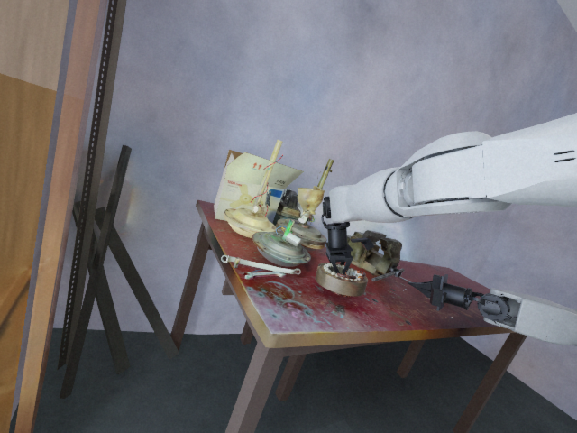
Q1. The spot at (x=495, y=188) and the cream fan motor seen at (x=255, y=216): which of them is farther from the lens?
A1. The cream fan motor seen at (x=255, y=216).

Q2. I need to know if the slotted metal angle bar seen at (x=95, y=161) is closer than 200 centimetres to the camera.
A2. Yes.

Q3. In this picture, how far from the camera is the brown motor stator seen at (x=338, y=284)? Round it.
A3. 69 centimetres.

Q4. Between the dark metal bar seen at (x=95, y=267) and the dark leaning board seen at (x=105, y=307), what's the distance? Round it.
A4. 22 centimetres.

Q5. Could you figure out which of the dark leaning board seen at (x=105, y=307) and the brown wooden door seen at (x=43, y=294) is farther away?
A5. The dark leaning board.

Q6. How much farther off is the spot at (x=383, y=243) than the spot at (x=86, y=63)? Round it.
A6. 52 centimetres.

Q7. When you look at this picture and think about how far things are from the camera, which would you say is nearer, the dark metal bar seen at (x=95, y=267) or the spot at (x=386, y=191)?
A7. The spot at (x=386, y=191).

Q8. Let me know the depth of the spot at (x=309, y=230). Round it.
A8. 105 centimetres.

